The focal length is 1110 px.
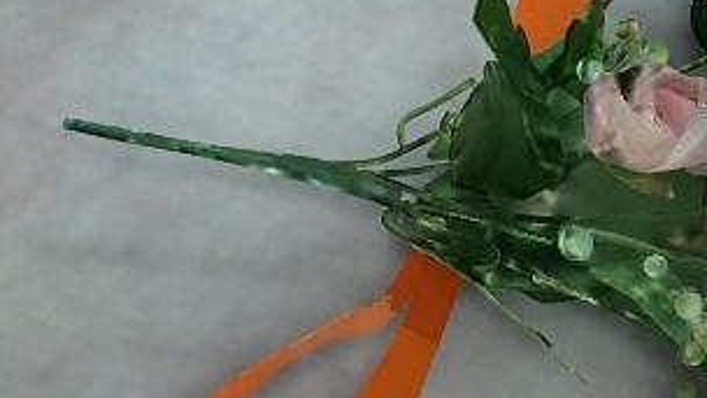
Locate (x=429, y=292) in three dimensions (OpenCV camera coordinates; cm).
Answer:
(2.5, 3.0, 36.4)

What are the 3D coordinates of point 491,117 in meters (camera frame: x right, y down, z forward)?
(0.040, -0.024, 0.323)

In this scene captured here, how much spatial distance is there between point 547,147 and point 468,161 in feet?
0.102

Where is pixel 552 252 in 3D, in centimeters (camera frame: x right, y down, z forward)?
(6.3, 1.7, 35.3)

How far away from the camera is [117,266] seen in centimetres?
39.4

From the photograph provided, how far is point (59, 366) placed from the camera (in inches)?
14.50

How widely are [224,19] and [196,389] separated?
0.186 m

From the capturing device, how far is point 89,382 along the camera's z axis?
36.2 centimetres

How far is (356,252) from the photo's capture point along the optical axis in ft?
1.260

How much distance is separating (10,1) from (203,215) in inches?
6.88

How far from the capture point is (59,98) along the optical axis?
1.507 ft

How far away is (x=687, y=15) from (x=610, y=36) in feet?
0.113

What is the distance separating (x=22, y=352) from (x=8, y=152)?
0.099 meters

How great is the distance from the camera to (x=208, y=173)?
41.9 cm

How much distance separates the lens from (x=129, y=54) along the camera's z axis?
1.554 feet

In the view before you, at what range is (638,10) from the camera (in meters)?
0.453

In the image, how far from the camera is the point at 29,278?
0.396 meters

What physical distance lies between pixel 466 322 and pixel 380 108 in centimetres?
10.7
